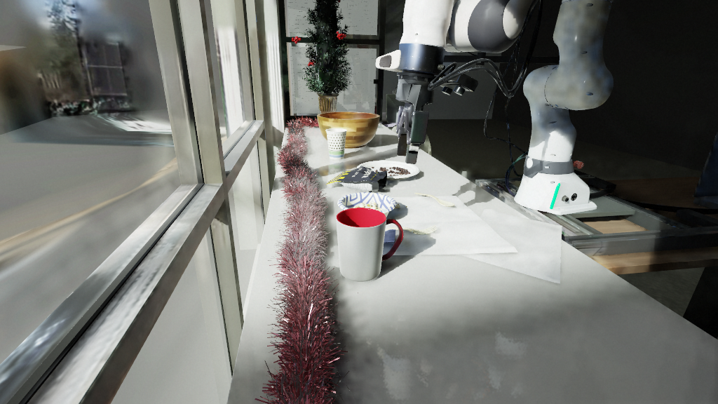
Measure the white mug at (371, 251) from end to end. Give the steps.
Actual size ≈ 12.6 cm
Endpoints: (368, 208), (373, 279)
Size in the image = √((373 − 368)² + (279 − 208)²) = 71 px
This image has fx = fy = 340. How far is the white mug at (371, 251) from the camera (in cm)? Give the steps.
Depth = focal length × actual size / size in the image = 340 × 12.6 / 71 = 60.3 cm
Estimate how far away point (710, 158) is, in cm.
110.7
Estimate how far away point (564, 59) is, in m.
0.844
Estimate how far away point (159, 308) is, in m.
0.484
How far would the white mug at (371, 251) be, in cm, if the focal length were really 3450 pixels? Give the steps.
Depth = focal length × actual size / size in the image = 3450 × 12.6 / 71 = 612.3 cm
